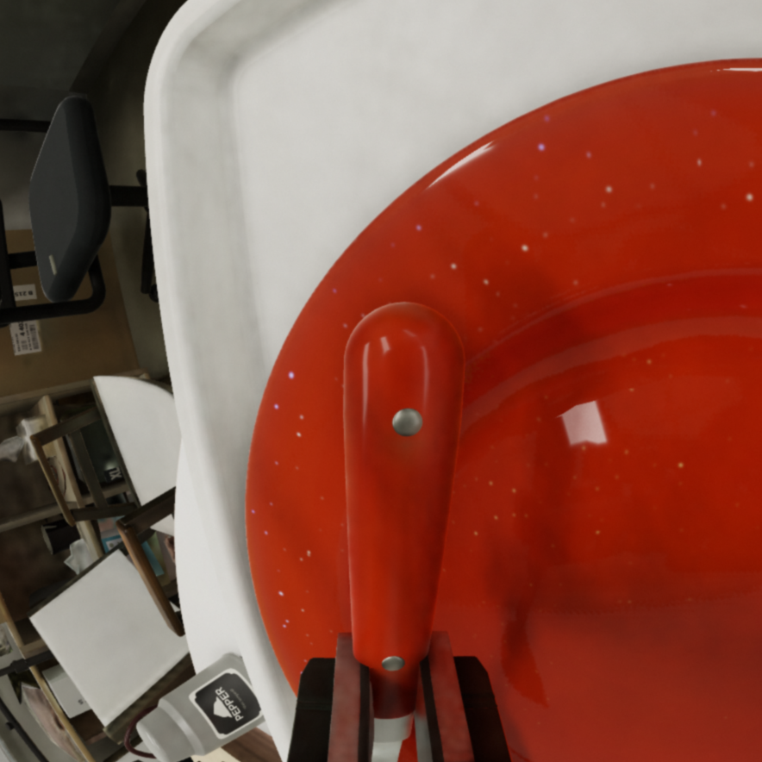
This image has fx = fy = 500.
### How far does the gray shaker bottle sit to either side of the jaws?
About 7.9 cm left.

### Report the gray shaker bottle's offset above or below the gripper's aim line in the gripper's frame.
13.4 cm down relative to the gripper axis.

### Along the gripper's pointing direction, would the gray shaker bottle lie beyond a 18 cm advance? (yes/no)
no

